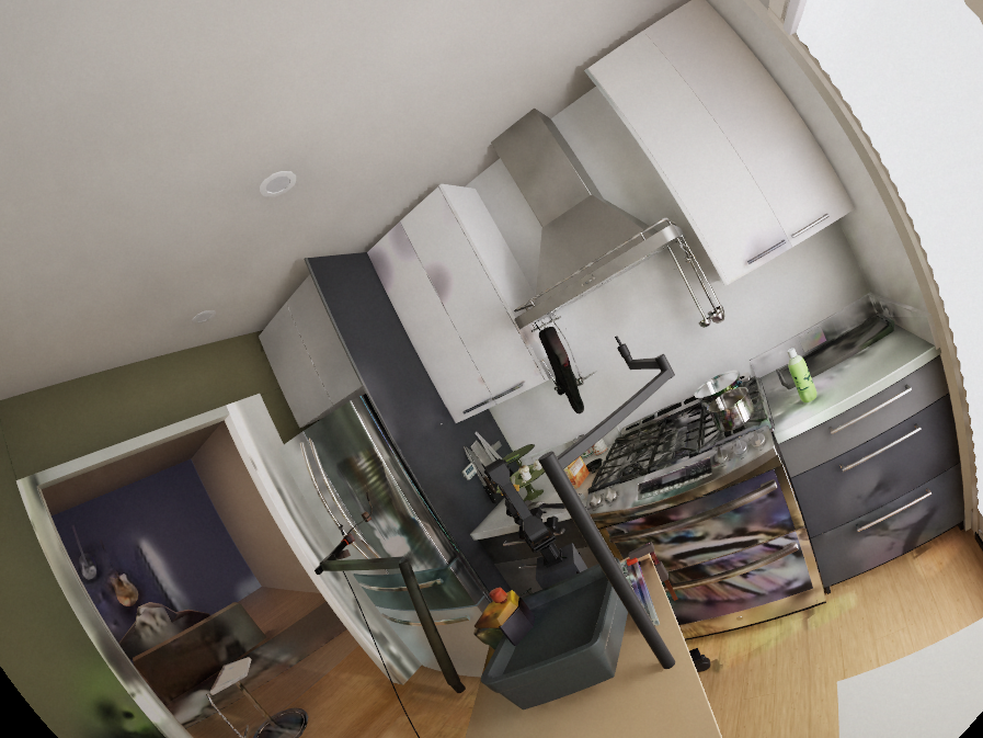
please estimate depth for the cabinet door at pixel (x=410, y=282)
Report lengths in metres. Roughly 2.18 metres from the viewpoint.
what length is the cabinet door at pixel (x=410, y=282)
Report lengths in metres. I make the cabinet door at pixel (x=410, y=282) about 1.06 metres.
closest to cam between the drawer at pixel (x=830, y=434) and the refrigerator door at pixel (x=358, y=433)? the drawer
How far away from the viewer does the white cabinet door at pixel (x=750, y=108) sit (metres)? It's roughly 1.32 metres from the lens.
